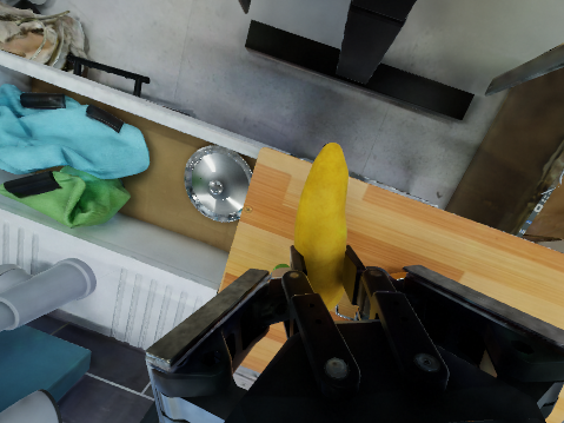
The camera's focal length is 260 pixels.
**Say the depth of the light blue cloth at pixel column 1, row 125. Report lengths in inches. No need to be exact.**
12 inches.

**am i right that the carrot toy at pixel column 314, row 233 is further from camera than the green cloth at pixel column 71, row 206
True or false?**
False.

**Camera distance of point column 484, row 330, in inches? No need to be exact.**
4 inches.

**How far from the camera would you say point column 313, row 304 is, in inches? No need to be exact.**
4 inches.

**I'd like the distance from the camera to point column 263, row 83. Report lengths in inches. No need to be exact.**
31 inches.

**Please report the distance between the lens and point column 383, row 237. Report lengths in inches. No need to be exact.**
10 inches.

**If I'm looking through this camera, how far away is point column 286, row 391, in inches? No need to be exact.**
3 inches.

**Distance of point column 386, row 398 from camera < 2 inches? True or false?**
False.

